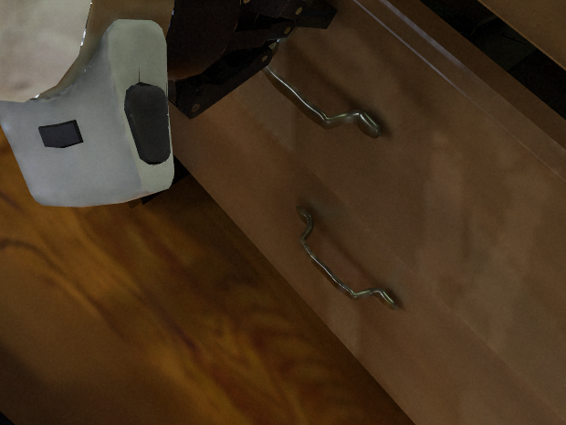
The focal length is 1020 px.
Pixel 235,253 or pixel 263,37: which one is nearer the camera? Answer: pixel 263,37
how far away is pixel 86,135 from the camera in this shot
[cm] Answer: 39.6 cm
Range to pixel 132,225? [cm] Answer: 130.0 cm
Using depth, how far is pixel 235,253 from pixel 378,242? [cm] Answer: 50.2 cm
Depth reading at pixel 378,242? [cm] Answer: 78.5 cm
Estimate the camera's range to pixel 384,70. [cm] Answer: 56.5 cm
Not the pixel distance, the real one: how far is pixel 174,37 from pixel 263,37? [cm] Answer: 10.1 cm
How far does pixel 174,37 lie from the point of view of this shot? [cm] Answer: 42.1 cm
